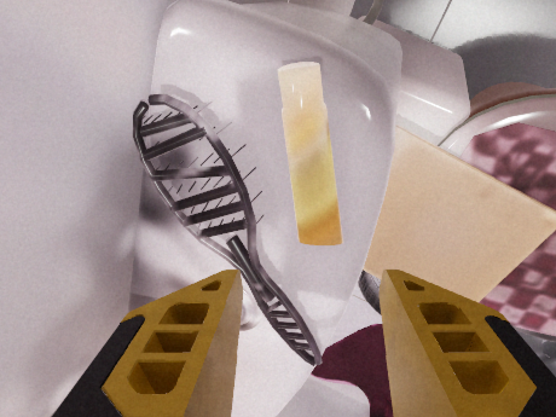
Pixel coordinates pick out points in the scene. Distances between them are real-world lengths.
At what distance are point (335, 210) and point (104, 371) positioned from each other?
0.170m

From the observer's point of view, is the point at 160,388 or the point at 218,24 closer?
the point at 160,388

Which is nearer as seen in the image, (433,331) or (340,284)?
(433,331)

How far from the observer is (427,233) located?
594 mm

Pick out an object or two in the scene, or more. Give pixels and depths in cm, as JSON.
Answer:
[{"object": "small yellow tube", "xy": [310, 116], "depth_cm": 20.6}, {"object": "black hairbrush", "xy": [249, 271], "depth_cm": 27.3}]

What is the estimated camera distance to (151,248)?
32.0 centimetres

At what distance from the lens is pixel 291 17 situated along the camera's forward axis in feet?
0.995

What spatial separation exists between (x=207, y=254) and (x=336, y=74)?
0.517 feet

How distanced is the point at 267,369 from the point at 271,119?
8.53 inches

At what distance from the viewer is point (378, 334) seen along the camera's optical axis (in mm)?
1256

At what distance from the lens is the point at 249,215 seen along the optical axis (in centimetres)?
25.1

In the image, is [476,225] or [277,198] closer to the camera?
[277,198]

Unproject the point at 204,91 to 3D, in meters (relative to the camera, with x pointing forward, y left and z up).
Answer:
(0.242, 0.041, 0.066)

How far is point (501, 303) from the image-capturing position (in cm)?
62.7

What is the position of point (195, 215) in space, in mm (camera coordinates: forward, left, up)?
(266, 52, -5)

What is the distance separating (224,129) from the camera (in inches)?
9.85

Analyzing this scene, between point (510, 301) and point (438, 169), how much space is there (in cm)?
25.5

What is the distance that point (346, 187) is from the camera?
24.2cm
